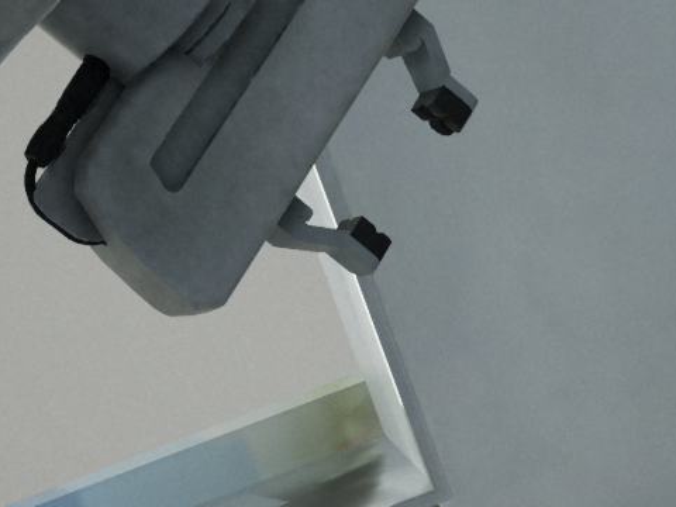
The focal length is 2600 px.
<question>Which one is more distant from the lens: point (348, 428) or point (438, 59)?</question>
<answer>point (348, 428)</answer>
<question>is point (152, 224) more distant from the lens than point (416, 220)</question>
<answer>Nope</answer>
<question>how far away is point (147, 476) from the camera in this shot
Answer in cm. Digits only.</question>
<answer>167</answer>
